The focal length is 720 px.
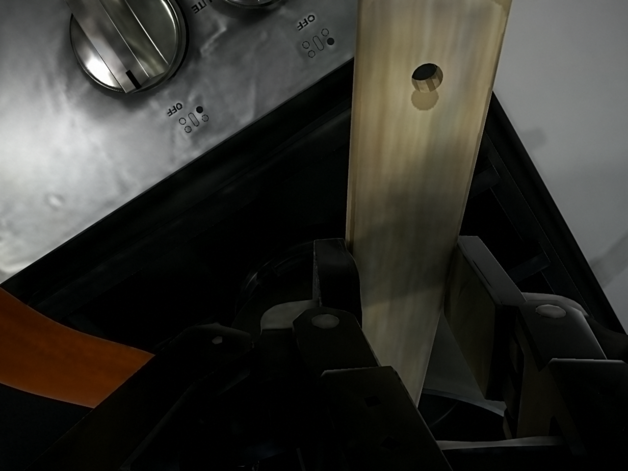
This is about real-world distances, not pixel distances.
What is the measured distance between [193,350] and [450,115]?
67mm

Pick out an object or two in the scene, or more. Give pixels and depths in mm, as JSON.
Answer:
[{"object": "black stove grate", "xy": [191, 217], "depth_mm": 355}]

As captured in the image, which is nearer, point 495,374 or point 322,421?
point 322,421

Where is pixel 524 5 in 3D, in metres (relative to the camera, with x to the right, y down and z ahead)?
(0.099, -0.108, 0.339)

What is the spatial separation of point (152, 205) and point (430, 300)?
0.781 feet

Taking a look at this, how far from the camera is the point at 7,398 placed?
1.403ft

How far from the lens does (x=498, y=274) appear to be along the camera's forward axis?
0.15m

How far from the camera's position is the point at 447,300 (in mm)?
173

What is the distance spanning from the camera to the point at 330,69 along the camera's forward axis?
340 millimetres

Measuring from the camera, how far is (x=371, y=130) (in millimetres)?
142

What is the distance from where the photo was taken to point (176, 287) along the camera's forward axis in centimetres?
44.3

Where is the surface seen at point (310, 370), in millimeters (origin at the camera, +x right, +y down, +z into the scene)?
(0, 21, 111)

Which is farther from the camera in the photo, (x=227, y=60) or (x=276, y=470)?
(x=276, y=470)

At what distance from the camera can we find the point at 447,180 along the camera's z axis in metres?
0.15

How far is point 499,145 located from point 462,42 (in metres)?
0.25

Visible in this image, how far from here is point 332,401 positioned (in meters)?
0.10

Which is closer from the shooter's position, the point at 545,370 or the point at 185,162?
the point at 545,370

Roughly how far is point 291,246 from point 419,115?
27.7 centimetres
